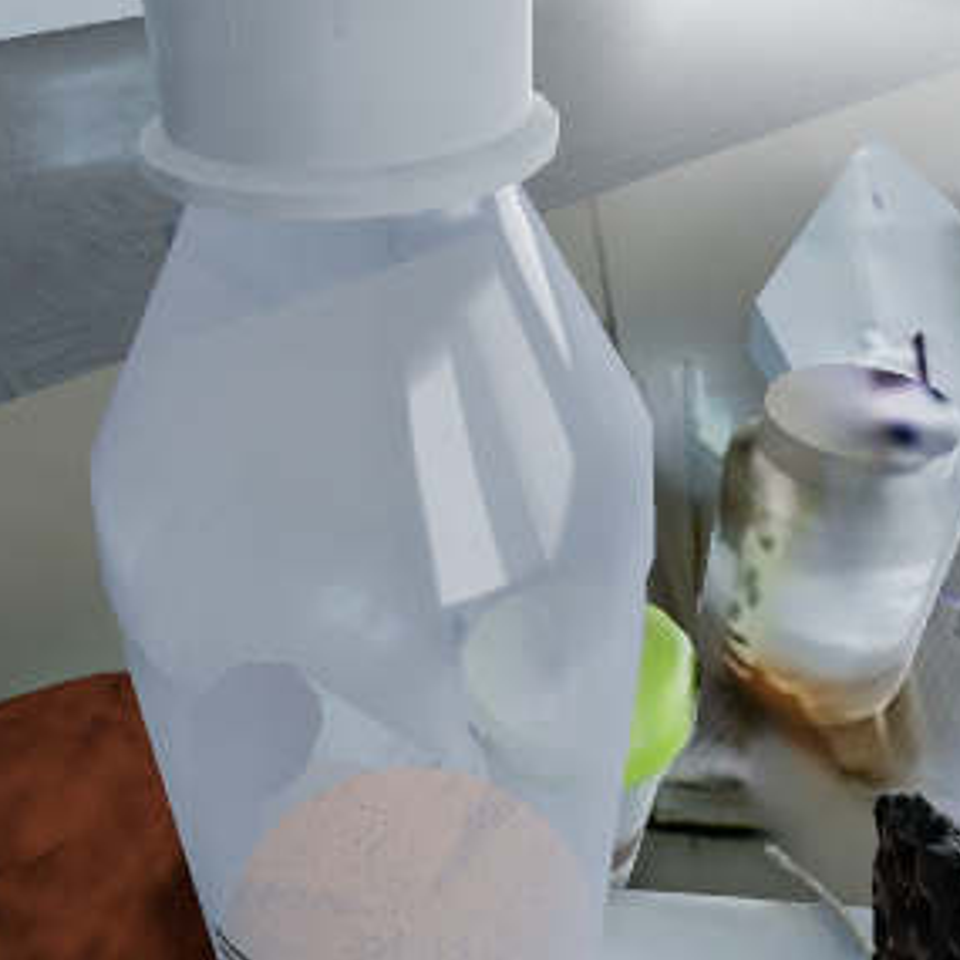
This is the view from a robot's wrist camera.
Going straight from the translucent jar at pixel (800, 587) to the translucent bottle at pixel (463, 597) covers 14.8 in.
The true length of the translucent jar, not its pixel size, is 6.6 in.
